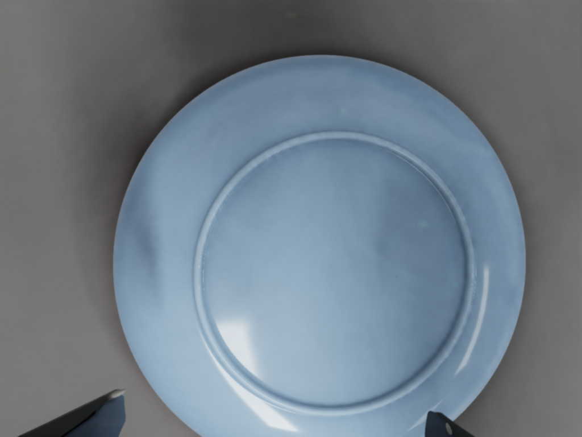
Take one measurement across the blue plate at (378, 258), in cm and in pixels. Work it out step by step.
Actual span ≈ 17.6 cm
Opposite edges: (113, 246), (525, 246)
Apparent span = 525 - 113 = 412 px
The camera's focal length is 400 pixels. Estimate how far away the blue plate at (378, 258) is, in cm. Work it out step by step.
Distance = focal length * actual span / apparent span = 400 * 17.6 / 412 = 17.1 cm
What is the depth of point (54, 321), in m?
0.20
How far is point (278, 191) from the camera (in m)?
0.16
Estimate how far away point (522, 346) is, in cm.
21.1
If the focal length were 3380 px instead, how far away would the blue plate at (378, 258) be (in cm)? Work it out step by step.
Distance = focal length * actual span / apparent span = 3380 * 17.6 / 412 = 144.4 cm
